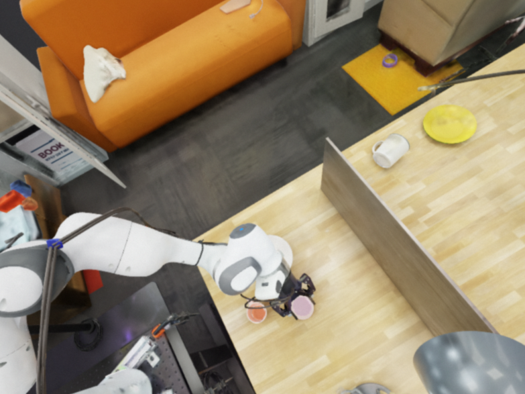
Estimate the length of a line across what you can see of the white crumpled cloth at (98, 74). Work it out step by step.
True span ≈ 28.6 cm
Edge pixels: (83, 74), (126, 74)
Apparent span = 126 - 83 = 43 px
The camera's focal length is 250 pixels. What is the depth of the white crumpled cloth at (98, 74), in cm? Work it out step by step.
Depth = focal length × true span / apparent span = 250 × 28.6 / 43 = 166.3 cm
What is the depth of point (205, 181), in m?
1.92
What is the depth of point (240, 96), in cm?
212.9
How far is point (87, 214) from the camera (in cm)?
47.9
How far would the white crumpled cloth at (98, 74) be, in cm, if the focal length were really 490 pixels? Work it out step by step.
Depth = focal length × true span / apparent span = 490 × 28.6 / 43 = 325.9 cm
